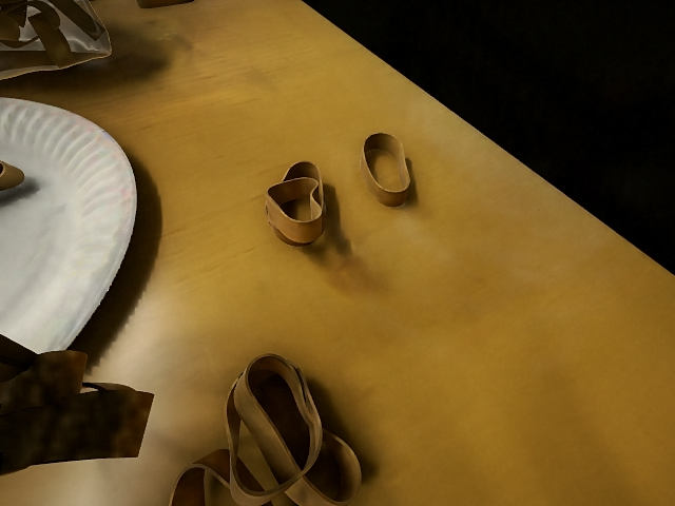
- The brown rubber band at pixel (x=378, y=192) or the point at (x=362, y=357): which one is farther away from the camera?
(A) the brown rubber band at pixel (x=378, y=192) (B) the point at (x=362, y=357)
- (A)
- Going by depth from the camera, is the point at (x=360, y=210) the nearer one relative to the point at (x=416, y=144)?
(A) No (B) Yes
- (B)
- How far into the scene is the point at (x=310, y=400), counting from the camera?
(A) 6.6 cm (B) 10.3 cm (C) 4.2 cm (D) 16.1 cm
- (B)
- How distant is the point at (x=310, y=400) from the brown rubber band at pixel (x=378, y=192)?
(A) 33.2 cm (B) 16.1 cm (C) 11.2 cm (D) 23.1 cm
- (C)
